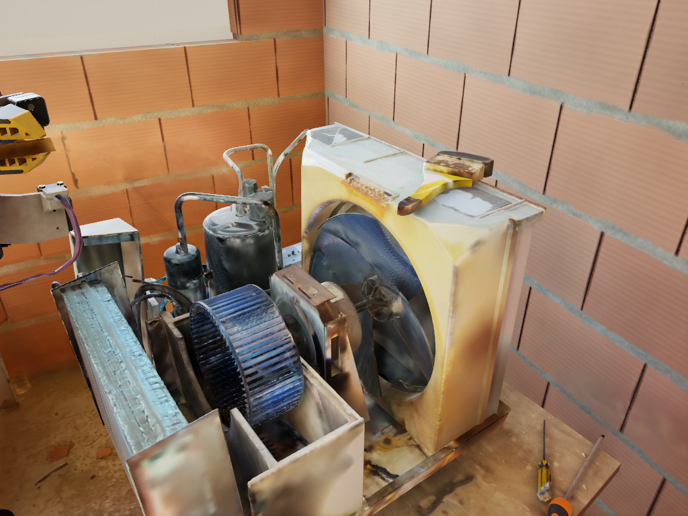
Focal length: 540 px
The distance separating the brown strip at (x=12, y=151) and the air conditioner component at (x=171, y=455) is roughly 42.8 centimetres.
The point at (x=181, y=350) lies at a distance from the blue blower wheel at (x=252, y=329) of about 15.6 centimetres.
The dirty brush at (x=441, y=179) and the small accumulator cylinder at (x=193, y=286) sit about 39.0 centimetres from each other.
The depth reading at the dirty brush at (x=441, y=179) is 67.6 centimetres.
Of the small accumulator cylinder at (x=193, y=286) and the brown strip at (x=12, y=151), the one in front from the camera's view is the brown strip.
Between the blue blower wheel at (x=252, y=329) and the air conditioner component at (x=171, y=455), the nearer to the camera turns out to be the air conditioner component.
